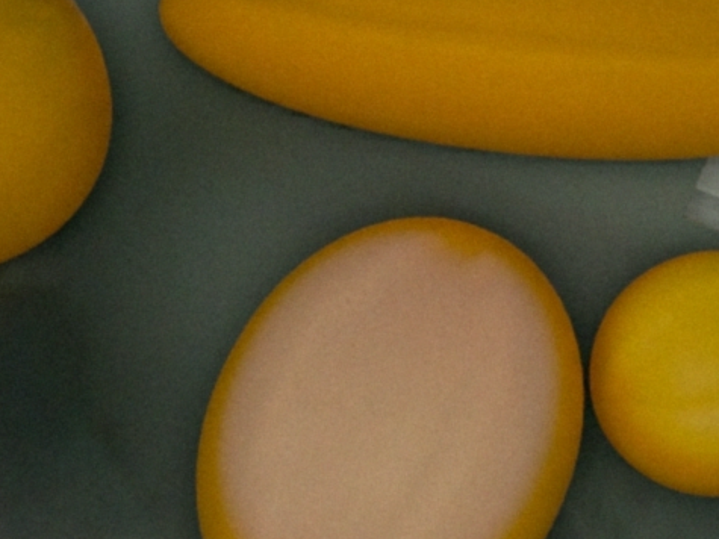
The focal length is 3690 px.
depth from camera for the spot at pixel column 188, row 208
Report lengths in centimeters. Tell me briefly.
Answer: Maybe 95.4 cm.
The small yellow-orange ball near column 681, row 377 — depth in centimeters? Tell me briefly.
Answer: Approximately 90.9 cm.
Compute the norm of the vector from the spot at pixel column 273, row 362 to the small yellow-orange ball near column 681, row 377. Report lengths in centimeters. Tell me briefly.
Answer: Around 10.1 cm.
Find the distance between the spot at pixel column 74, row 230 and the spot at pixel column 270, row 59. Report lengths in centimeters. Tell me briefly.
Answer: roughly 6.8 cm
Compute the norm of the vector from the spot at pixel column 183, row 227 to the spot at pixel column 429, row 379. Report lengths in centimeters. Tell me briefly.
Answer: approx 9.4 cm
At what distance from the camera does the spot at pixel column 28, row 305 appear in centimeters? Answer in a sentence.
Answer: The depth is 94.6 cm.
what's the real distance the spot at pixel column 28, row 305 to the spot at pixel column 188, row 208
Report lengths in centimeters. Tell me briefly.
Answer: Around 4.8 cm, point to point.
Estimate the camera's range to the spot at pixel column 270, row 59. Report lengths in centimeters. Tell me briefly.
Answer: 93.8 cm, roughly.
